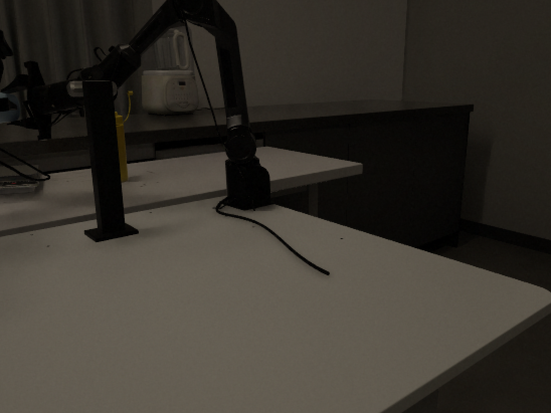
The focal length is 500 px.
Question: How far would I have to move to get from the surface at [92, 97] to the surface at [407, 158] in a straight line?
Options: 192.4 cm | 104.9 cm
Answer: 192.4 cm

Question: How far would I have to move to get from the surface at [49, 134] to the surface at [359, 409] in a straight line?
Options: 47.3 cm | 91.3 cm
Answer: 91.3 cm

Question: How far would I have to move to get from the surface at [227, 326] to the surface at [526, 287] in a straight line?
Options: 17.6 cm | 39.0 cm | 26.2 cm
Answer: 39.0 cm

Question: Determine whether the surface at [359, 409] or the surface at [49, 134] is closer to the camera.
Options: the surface at [359, 409] | the surface at [49, 134]
Answer: the surface at [359, 409]

Question: the depth at the surface at [245, 174]?
Options: 101.3 cm | 62.7 cm | 38.8 cm
Answer: 101.3 cm

Question: please estimate depth for the surface at [526, 287]
Options: 64.7 cm | 36.1 cm
Answer: 64.7 cm

